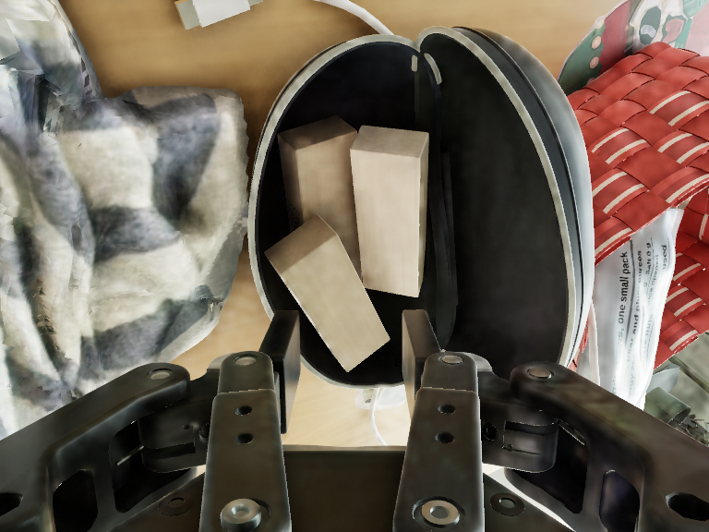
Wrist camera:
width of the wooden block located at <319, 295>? 25mm
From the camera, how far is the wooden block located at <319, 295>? 211mm
